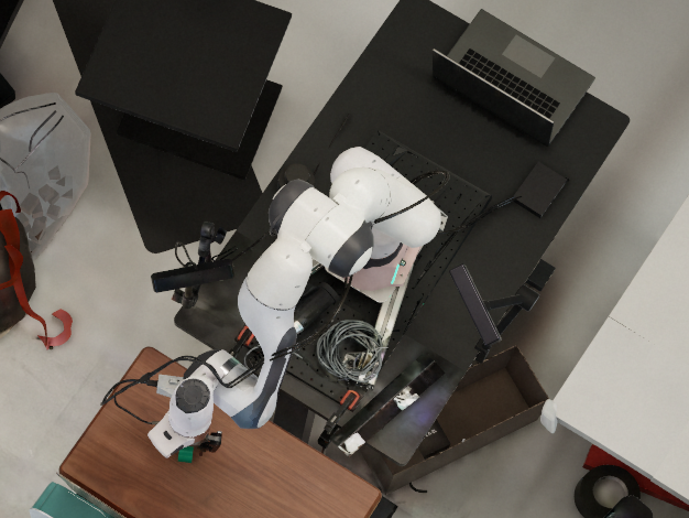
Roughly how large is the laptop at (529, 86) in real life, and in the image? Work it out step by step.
Real span ≈ 31.0 cm
Edge pixels: (456, 42), (572, 112)
Apparent span = √((572 - 456)² + (112 - 42)²) = 135 px
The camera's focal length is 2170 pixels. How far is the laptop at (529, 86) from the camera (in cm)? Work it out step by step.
Depth = focal length × real span / apparent span = 2170 × 31.0 / 135 = 498.3 cm
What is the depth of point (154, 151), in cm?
566.1
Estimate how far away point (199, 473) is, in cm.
459.2
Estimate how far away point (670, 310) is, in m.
4.658
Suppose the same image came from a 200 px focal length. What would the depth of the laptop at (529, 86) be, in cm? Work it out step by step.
Depth = focal length × real span / apparent span = 200 × 31.0 / 135 = 45.9 cm
